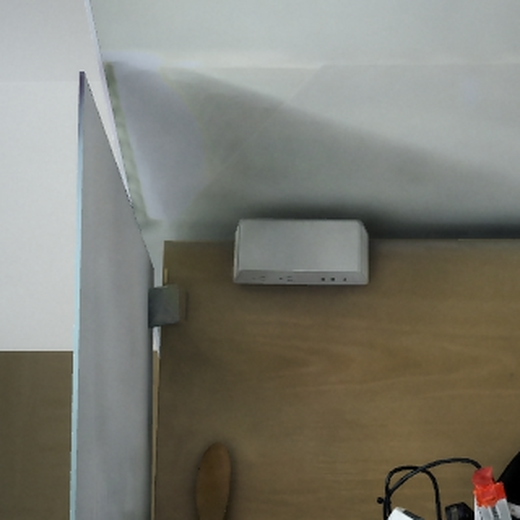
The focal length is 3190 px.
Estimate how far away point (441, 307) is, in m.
4.514
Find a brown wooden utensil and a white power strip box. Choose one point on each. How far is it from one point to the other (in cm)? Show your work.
Brown wooden utensil: pixel (218, 460), depth: about 442.0 cm
White power strip box: pixel (264, 257), depth: about 449.0 cm
Gap across the image: about 28.8 cm
Depth gap = 449.0 - 442.0 = 7.0 cm
Straight-line distance = sqrt(gap across the image^2 + depth gap^2) = sqrt(28.8^2 + 7.0^2) = 29.6 cm
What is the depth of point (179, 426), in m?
4.451
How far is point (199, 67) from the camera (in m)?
4.137
